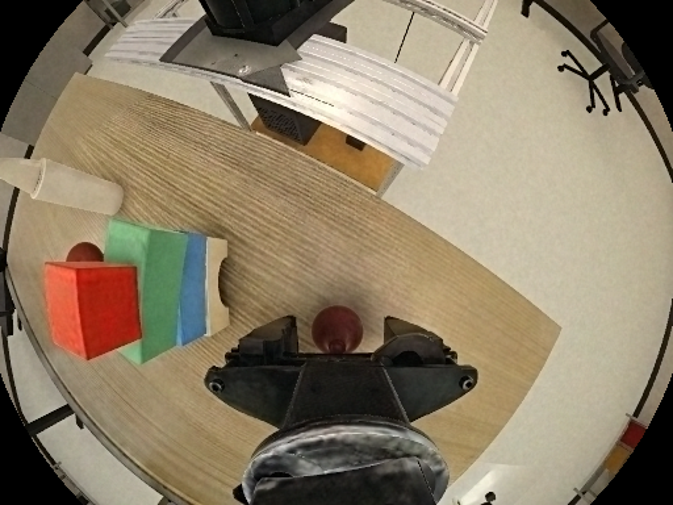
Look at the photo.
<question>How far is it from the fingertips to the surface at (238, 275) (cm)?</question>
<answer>The fingertips are 7.9 centimeters from the surface at (238, 275).</answer>
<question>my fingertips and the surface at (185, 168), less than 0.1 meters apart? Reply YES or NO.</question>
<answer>NO</answer>
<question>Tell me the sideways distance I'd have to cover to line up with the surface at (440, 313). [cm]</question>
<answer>Maybe 7.0 centimeters to the right.</answer>
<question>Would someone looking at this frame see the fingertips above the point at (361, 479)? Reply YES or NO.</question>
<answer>YES.</answer>
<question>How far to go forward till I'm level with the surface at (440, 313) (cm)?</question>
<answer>1.7 centimeters along the approach axis.</answer>
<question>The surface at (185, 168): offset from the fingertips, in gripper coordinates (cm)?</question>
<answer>The hand-frame displacement from the fingertips to the surface at (185, 168) is 12.0 centimeters to the left, 11.6 centimeters up and 1.7 centimeters forward.</answer>
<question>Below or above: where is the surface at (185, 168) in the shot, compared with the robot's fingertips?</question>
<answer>The surface at (185, 168) appears above the robot's fingertips in the shot.</answer>
